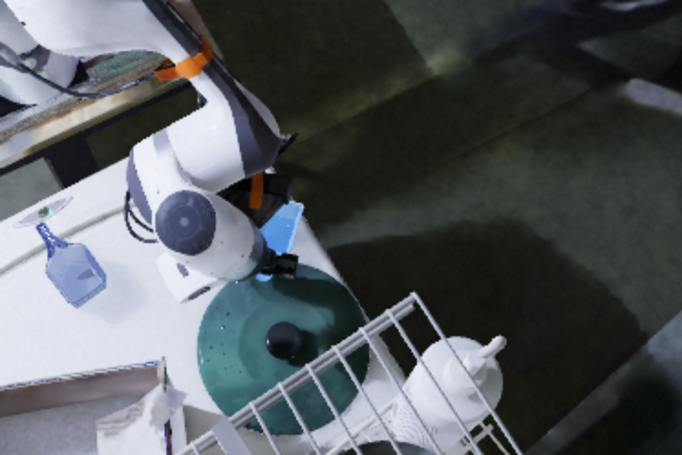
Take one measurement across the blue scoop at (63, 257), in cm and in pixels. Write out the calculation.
Actual size: about 13.2 cm
Opposite edges: (38, 223), (93, 297)
Apparent size = sqrt((93 - 38)^2 + (297 - 223)^2) = 92 px
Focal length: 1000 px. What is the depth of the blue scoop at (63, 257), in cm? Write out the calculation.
Distance = focal length * actual size / apparent size = 1000 * 13.2 / 92 = 143.5 cm
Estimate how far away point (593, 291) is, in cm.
245.6
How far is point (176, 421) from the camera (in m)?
1.249
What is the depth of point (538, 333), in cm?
240.4
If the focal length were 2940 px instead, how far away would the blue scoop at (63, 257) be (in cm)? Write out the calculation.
Distance = focal length * actual size / apparent size = 2940 * 13.2 / 92 = 421.8 cm
